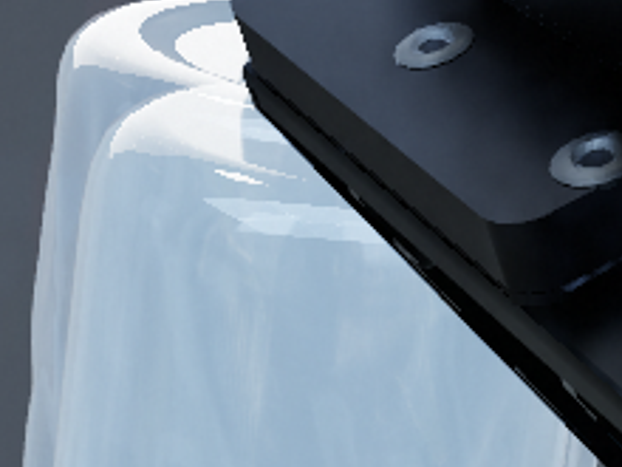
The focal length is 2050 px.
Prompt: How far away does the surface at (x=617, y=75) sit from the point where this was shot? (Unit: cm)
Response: 12.7

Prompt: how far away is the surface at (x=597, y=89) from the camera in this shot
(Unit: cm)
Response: 12.7

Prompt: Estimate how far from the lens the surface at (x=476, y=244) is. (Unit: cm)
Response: 12.3

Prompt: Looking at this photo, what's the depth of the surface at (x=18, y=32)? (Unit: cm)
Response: 29.9

